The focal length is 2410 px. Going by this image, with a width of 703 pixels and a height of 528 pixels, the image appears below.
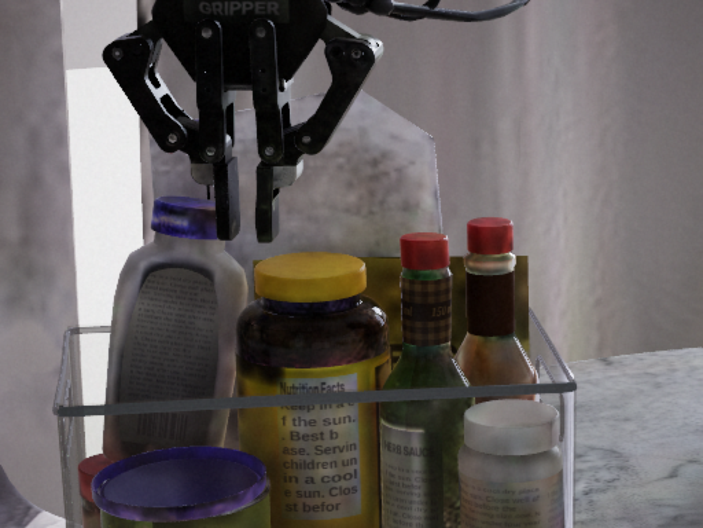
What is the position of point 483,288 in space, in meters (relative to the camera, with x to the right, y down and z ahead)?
(0.067, 0.012, 1.228)

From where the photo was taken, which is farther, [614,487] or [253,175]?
[614,487]

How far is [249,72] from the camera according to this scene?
1.12 metres

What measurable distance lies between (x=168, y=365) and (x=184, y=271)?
0.05 m

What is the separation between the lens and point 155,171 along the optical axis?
49.86 inches

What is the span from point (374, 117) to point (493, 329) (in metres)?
0.13

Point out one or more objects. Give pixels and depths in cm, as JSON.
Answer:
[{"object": "red capped green bottle", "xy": [434, 290], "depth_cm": 119.1}]

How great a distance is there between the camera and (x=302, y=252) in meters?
1.25

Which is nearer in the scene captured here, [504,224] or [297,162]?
[297,162]

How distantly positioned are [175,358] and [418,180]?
158mm

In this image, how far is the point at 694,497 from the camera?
136.5cm

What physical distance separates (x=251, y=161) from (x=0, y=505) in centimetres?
102.5

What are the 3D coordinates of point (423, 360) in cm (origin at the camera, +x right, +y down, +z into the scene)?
(3.6, 4.8, 119.9)

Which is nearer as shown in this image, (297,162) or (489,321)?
(297,162)

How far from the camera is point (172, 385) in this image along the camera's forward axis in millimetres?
1239

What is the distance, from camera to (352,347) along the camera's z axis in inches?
47.42

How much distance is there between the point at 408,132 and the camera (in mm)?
1262

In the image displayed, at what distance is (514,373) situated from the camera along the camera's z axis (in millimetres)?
1232
